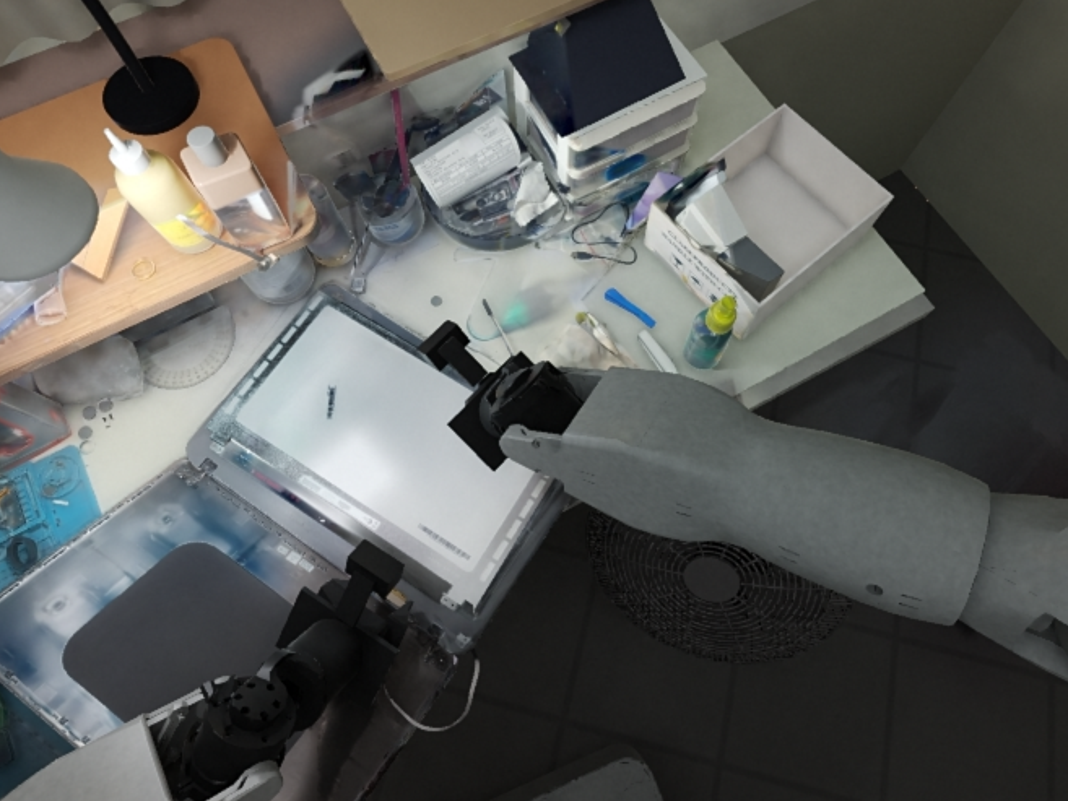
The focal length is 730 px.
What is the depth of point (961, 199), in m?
1.881
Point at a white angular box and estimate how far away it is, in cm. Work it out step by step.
Position in the image: (709, 231)
Endpoints: (695, 199), (730, 246)
Size in pixels = sqrt((730 - 695)**2 + (246 - 199)**2) = 59 px
Physical size ~ 6.9 cm
Depth = focal length * physical size / size in pixels = 730 * 6.9 / 59 = 85.4 cm
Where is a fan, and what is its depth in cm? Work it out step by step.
Position in the image: (698, 567)
Endpoints: (591, 568), (833, 632)
Size in pixels = sqrt((833 - 591)**2 + (632 - 568)**2) = 250 px
Physical size ~ 44.3 cm
Depth = focal length * physical size / size in pixels = 730 * 44.3 / 250 = 129.4 cm
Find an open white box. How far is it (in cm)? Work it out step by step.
Position in the image: (805, 192)
Endpoints: (682, 283), (839, 151)
Size in pixels = sqrt((839 - 682)**2 + (283 - 151)**2) = 205 px
Physical size ~ 24.2 cm
Depth = focal length * physical size / size in pixels = 730 * 24.2 / 205 = 86.2 cm
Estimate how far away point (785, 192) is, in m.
0.951
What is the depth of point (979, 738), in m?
1.498
